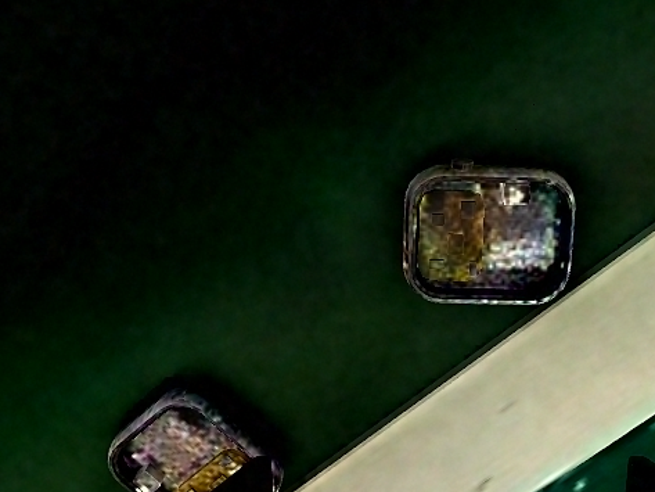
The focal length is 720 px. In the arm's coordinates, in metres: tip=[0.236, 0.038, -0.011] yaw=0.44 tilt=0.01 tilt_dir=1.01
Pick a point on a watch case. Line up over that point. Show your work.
Watch case: pixel (478, 246)
Where the gripper would land: (440, 294)
Offset right in the picture ≈ 0.010 m
Offset up in the picture ≈ 0.019 m
Picture right, in the arm's axes = (cos(yaw), sin(yaw)) = (cos(0.44), sin(0.44)) = (0.905, 0.426)
Picture up, in the arm's axes = (-sin(yaw), cos(yaw)) = (-0.426, 0.905)
Move = offset right × picture right + offset up × picture up = 0.010 × (0.905, 0.426) + 0.019 × (-0.426, 0.905) = (0.001, 0.021) m
New position = tip + move = (0.236, 0.038) + (0.001, 0.021) = (0.237, 0.059) m
Length of the move = √(0.001² + 0.021²) = 0.021 m
Lined up to begin with (within 0.02 m)? 0.021 ≥ 0.02, so no
